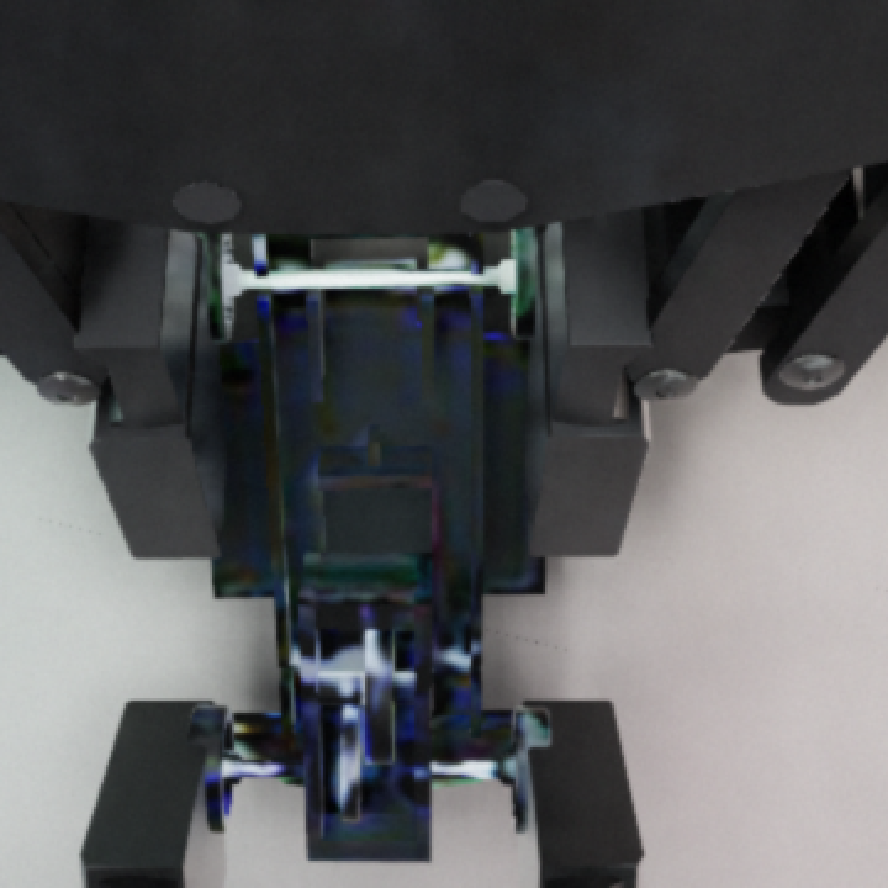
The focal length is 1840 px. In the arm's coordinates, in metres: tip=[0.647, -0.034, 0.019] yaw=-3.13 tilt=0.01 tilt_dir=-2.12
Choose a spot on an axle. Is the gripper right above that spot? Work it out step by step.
Axle: pixel (521, 302)
Spot straight below the gripper: (376, 672)
Offset right in the image ≈ 0.011 m
Offset up in the image ≈ 0.040 m
Image right, in the arm's axes = (cos(yaw), sin(yaw)) = (cos(-3.13), sin(-3.13)) = (-1.000, -0.012)
Image up, in the arm's axes = (-sin(yaw), cos(yaw)) = (0.012, -1.000)
Move = offset right * image right + offset up * image up = 0.011 * (-1.000, -0.012) + 0.040 * (0.012, -1.000) = (-0.011, -0.040) m
Goal = tip + move = (0.647, -0.034) + (-0.011, -0.040) = (0.636, -0.074) m
Distance to move = sqrt((-0.011)^2 + (-0.040)^2) = 0.041 m
Lined up (within 0.02 m)? 0.041 >= 0.02, so no
